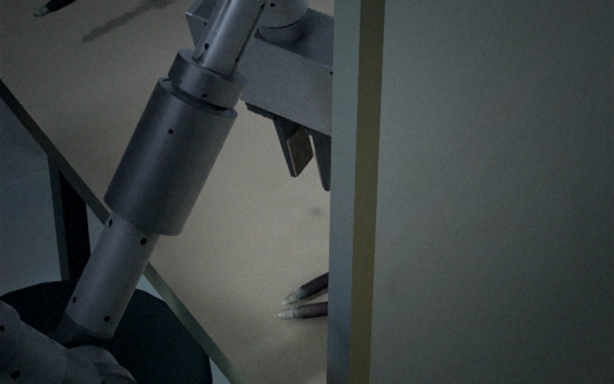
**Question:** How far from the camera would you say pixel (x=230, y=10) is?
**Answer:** That's 1.26 metres.

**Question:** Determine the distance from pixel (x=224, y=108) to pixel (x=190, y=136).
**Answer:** That's roughly 0.03 metres.

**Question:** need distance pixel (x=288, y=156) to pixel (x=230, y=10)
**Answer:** Somewhere around 0.25 metres.

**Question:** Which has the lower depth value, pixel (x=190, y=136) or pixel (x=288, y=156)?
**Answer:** Pixel (x=190, y=136), I think.

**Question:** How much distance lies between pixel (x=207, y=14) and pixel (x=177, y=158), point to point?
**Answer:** It comes to 0.16 metres.

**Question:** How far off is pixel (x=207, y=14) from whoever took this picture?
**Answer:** It's roughly 1.40 metres from the lens.

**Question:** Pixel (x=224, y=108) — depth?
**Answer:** It's 1.28 metres away.

